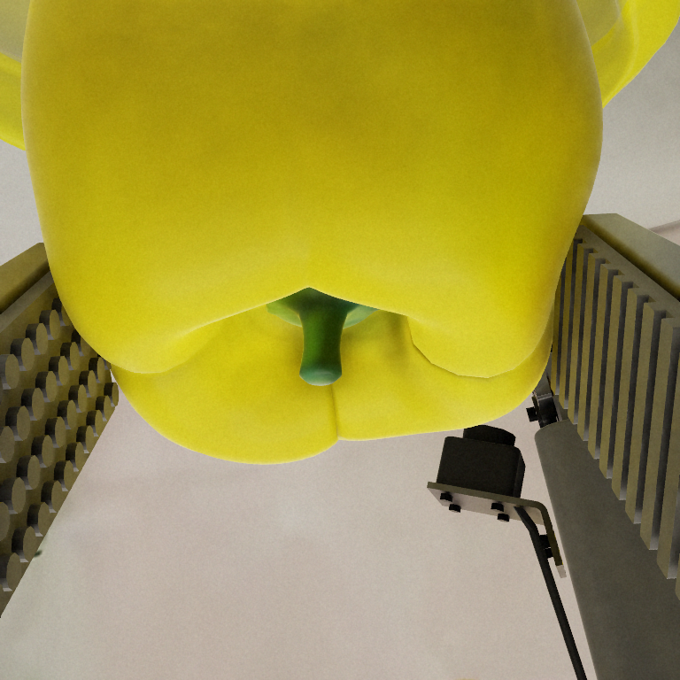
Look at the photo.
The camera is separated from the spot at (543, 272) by 8.2 cm.
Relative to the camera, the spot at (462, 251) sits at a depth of 7.5 cm.
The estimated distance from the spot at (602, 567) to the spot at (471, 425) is 10.3 cm.
